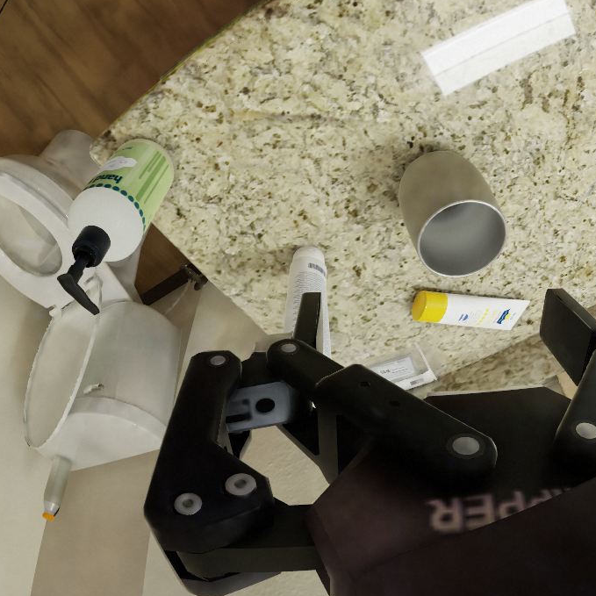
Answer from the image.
> Which has more distance from the camera: the toilet lid at x=46, y=384 or point x=459, y=346? Reply in plain English.
Of point x=459, y=346 and the toilet lid at x=46, y=384, the camera is farther from the toilet lid at x=46, y=384.
> Let me know the depth of the clear plastic packet at x=415, y=358. Reply in plain English.
From the viewpoint of this photo, the clear plastic packet at x=415, y=358 is 611 mm away.
> Depth to the green soap pump bottle at x=124, y=183, please. Reply in plain English.
The camera sees the green soap pump bottle at x=124, y=183 at a depth of 333 mm.
